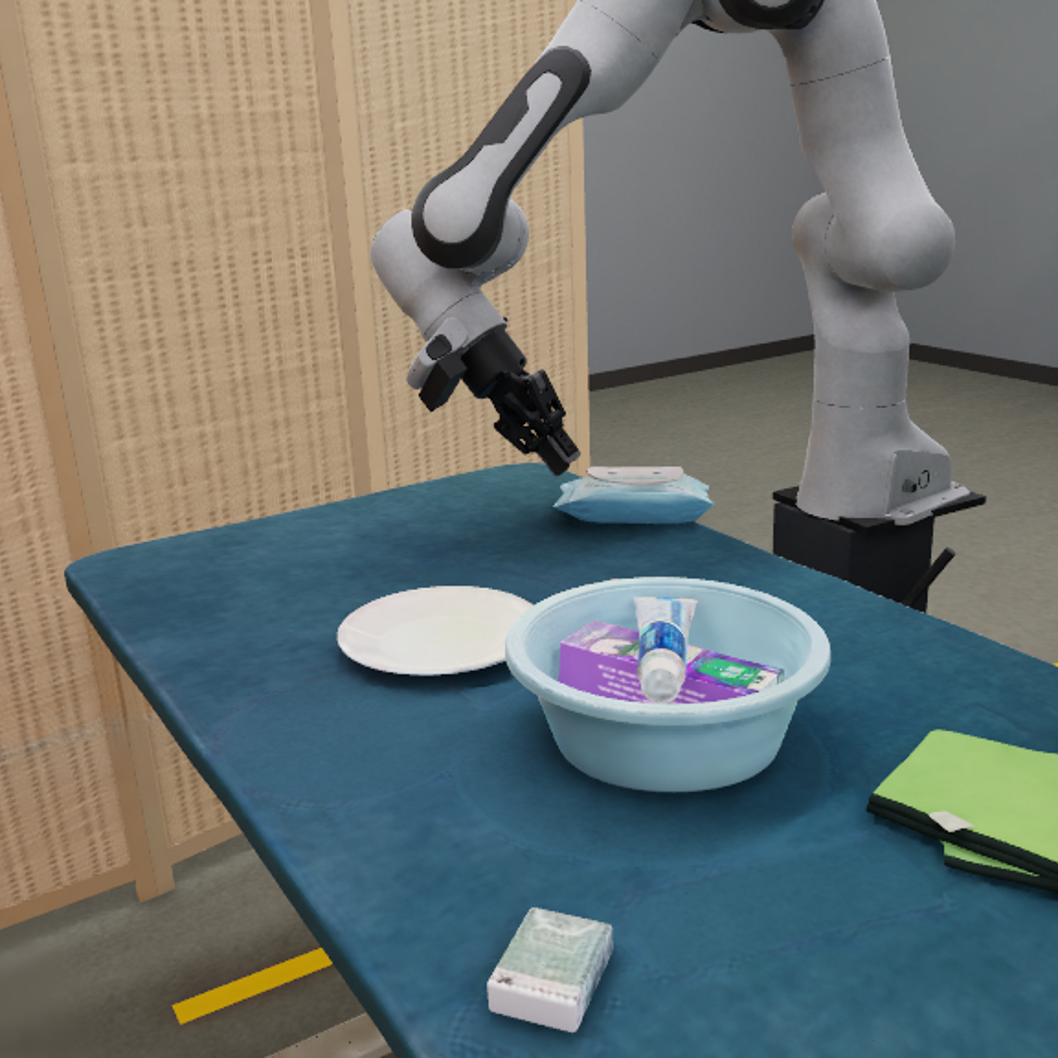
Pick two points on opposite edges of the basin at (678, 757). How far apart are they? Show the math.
True size ≈ 22.0 cm
Edges: (521, 684), (818, 684)
Apparent size = 818 - 521 = 297 px
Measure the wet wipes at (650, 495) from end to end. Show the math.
True size ≈ 18.4 cm
Edges: (562, 495), (707, 495)
Apparent size = 707 - 562 = 145 px
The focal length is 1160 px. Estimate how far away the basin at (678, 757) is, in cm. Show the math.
Depth = focal length · true size / apparent size = 1160 · 22.0 / 297 = 85.9 cm
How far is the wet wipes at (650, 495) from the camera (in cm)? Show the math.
Depth = focal length · true size / apparent size = 1160 · 18.4 / 145 = 147.2 cm
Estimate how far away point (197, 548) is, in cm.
145.4
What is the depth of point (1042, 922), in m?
0.728
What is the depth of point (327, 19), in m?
1.833
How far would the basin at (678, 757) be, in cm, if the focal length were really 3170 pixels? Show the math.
Depth = focal length · true size / apparent size = 3170 · 22.0 / 297 = 234.8 cm
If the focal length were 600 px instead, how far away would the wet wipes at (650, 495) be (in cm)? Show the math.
Depth = focal length · true size / apparent size = 600 · 18.4 / 145 = 76.1 cm
